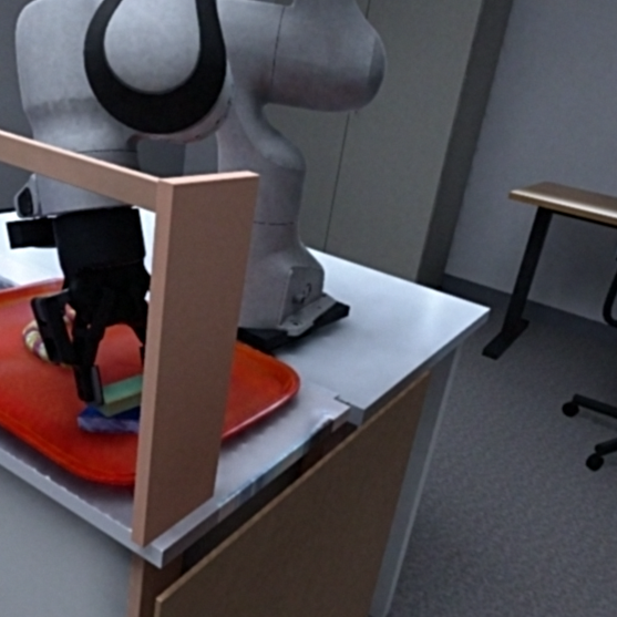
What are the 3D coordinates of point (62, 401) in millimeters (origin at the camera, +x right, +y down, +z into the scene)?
(-242, 92, 623)

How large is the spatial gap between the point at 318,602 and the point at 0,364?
18.61 inches

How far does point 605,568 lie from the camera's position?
1.665 meters

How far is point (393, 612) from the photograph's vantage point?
1413mm

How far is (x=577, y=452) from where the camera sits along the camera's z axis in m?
2.202

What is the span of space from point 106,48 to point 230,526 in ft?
1.435

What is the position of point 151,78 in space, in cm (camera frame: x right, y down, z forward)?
(-10.6, -15.5, 42.4)

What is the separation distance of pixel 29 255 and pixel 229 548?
2.257ft

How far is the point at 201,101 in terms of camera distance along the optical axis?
44.5cm

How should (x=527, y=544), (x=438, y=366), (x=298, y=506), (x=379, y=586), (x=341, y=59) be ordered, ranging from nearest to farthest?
(x=298, y=506) → (x=341, y=59) → (x=438, y=366) → (x=379, y=586) → (x=527, y=544)

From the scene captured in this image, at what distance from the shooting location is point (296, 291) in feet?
2.772

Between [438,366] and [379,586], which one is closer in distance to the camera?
[438,366]

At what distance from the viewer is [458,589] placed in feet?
4.946

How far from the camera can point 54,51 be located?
1.634 ft

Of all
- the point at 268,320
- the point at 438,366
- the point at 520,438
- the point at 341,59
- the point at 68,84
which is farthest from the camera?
the point at 520,438

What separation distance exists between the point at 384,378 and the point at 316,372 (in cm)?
9.1

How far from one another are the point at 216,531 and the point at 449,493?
4.582 ft

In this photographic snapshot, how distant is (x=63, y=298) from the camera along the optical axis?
0.534 meters

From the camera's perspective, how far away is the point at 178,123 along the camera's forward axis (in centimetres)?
45.2

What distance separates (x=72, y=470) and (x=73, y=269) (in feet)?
0.543

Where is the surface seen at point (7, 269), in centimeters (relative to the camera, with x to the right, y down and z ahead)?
(-44.5, -5.7, 93.1)

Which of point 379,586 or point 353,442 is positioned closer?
point 353,442

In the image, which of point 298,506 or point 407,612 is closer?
point 298,506
